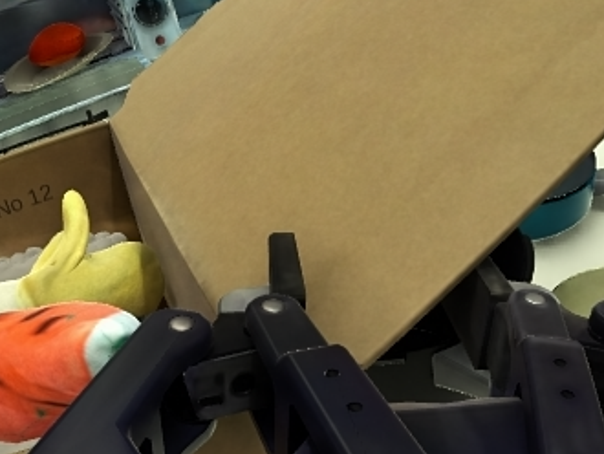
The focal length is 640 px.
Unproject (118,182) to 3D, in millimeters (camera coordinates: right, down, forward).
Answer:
(-107, -27, 359)

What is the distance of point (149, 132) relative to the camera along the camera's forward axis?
294mm

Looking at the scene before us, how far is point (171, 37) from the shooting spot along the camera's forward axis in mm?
718

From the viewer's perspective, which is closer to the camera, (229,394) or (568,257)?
(229,394)

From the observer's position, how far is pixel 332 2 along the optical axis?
273 millimetres

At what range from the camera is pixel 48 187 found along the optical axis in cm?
34.2

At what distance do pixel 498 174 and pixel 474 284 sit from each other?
3.0 cm

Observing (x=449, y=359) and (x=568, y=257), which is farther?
(x=568, y=257)

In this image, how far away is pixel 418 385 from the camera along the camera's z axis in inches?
8.15

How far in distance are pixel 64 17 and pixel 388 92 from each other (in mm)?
741

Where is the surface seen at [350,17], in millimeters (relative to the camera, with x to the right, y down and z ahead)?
(21, -87, 255)

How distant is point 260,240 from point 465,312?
0.069 m

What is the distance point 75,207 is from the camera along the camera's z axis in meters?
0.297

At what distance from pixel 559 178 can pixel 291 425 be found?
0.298ft

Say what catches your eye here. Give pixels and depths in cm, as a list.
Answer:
- red toy tomato [55,37]: 69.5 cm

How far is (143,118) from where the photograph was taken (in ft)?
1.017

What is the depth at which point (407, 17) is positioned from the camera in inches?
9.09

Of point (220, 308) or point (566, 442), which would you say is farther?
point (220, 308)
